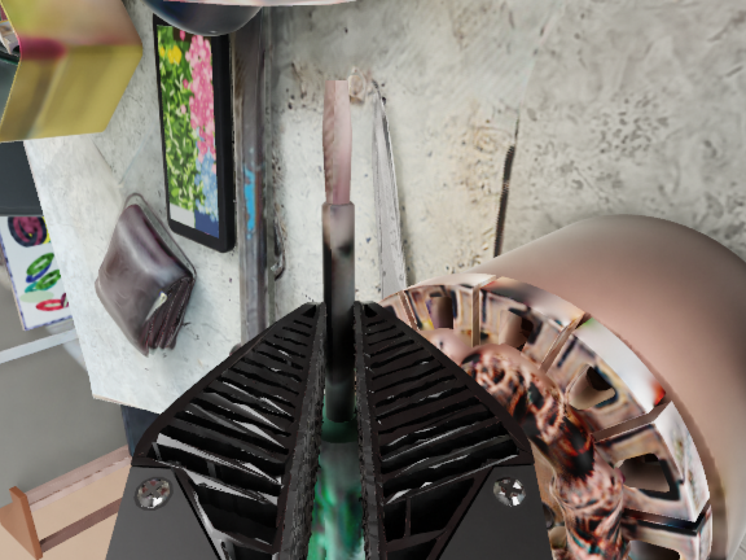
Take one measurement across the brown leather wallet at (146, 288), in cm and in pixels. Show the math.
Real size: about 9.4 cm
Edge pixels: (110, 242), (177, 328)
Size in the image = sqrt((177 - 110)^2 + (328 - 242)^2) = 109 px
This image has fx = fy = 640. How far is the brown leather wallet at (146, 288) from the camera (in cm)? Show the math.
Distance from the camera = focal length * real size / size in the image = 640 * 9.4 / 109 = 55.2 cm
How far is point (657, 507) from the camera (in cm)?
16.8
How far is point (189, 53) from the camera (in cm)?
43.9
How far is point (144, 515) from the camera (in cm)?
9.3
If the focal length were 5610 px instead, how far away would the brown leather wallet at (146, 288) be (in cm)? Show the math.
Distance from the camera = focal length * real size / size in the image = 5610 * 9.4 / 109 = 483.8 cm
